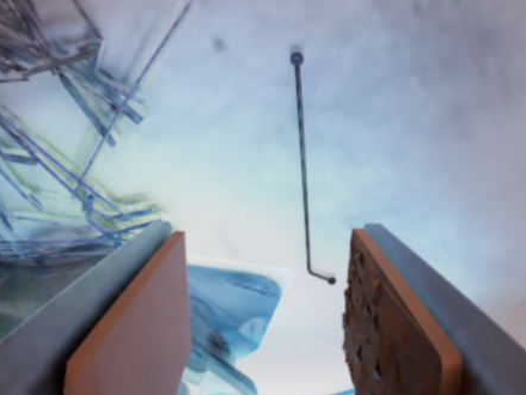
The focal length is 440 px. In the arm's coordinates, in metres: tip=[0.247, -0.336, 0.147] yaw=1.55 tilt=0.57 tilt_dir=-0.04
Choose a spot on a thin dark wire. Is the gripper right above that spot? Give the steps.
Thin dark wire: at (294, 61)
Going straight down, the gripper lands at: (271, 140)
Gap right in the picture: about 0.004 m
Gap up in the picture: about 0.025 m
Picture right, in the arm's axes = (cos(yaw), sin(yaw)) = (cos(1.55), sin(1.55)) = (0.021, 1.000)
Picture up, in the arm's axes = (-sin(yaw), cos(yaw)) = (-1.000, 0.021)
Move = gap right * picture right + gap up * picture up = 0.004 * (0.021, 1.000) + 0.025 * (-1.000, 0.021) = (-0.025, 0.005) m
New position = tip + move = (0.247, -0.336) + (-0.025, 0.005) = (0.222, -0.331) m
Distance to move = sqrt((-0.025)^2 + 0.005^2) = 0.025 m
Lined up (within 0.02 m)? 0.025 >= 0.02, so no
